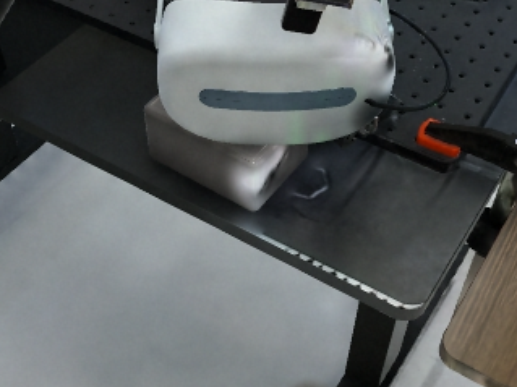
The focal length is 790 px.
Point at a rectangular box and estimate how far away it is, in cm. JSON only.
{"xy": [234, 177], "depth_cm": 61.5}
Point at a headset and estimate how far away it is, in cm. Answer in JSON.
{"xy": [273, 70], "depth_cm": 53.1}
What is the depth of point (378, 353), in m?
1.126
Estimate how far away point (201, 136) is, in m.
0.608
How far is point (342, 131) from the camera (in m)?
0.598
